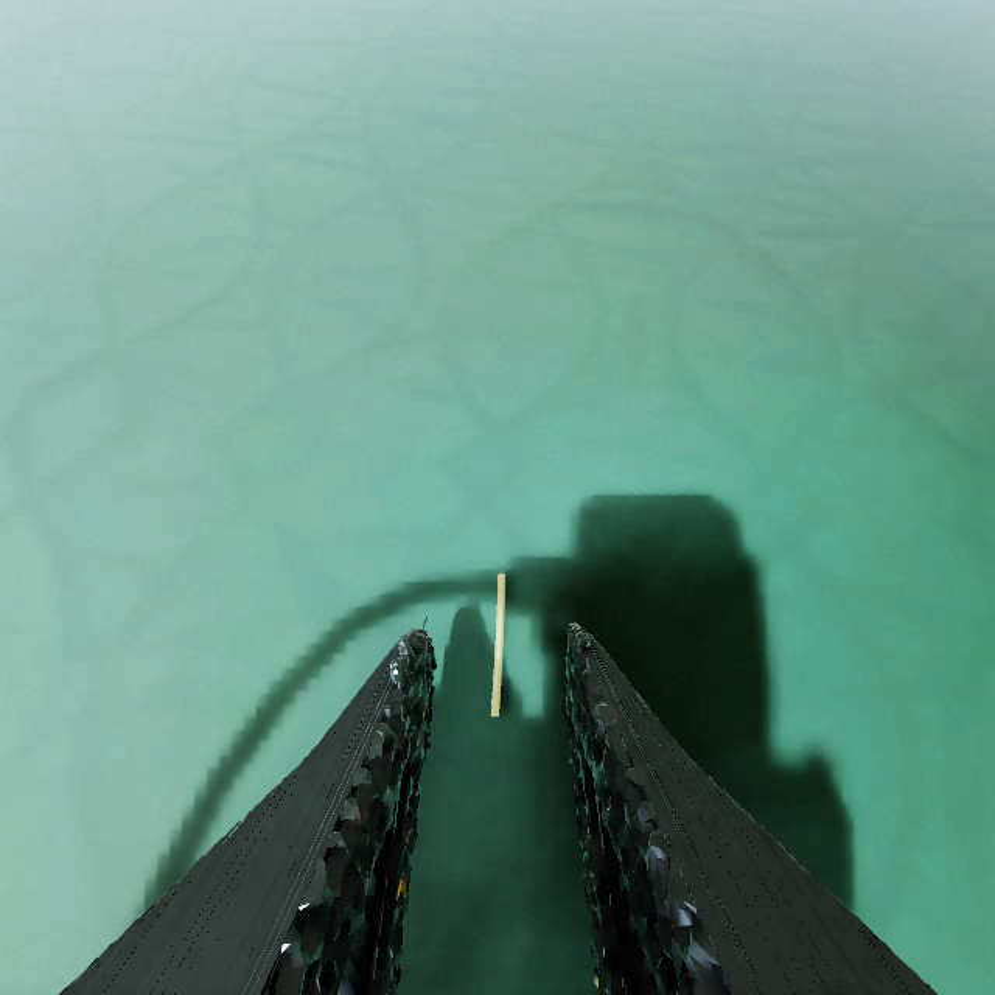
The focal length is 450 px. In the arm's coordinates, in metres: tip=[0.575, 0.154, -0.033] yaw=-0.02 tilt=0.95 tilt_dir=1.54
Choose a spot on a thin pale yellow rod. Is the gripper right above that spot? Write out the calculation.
Thin pale yellow rod: pixel (502, 579)
Spot straight below the gripper: (495, 656)
Offset right in the image ≈ 0.002 m
Offset up in the image ≈ 0.019 m
Image right, in the arm's axes = (cos(yaw), sin(yaw)) = (cos(-0.02), sin(-0.02)) = (1.000, -0.020)
Image up, in the arm's axes = (-sin(yaw), cos(yaw)) = (0.020, 1.000)
Move = offset right · image right + offset up · image up = 0.002 · (1.000, -0.020) + 0.019 · (0.020, 1.000) = (0.002, 0.019) m
Target = tip + move = (0.575, 0.154) + (0.002, 0.019) = (0.577, 0.173) m
Distance to move = √(0.002² + 0.019²) = 0.019 m
Lined up (within 0.02 m)? 0.019 < 0.02, so yes
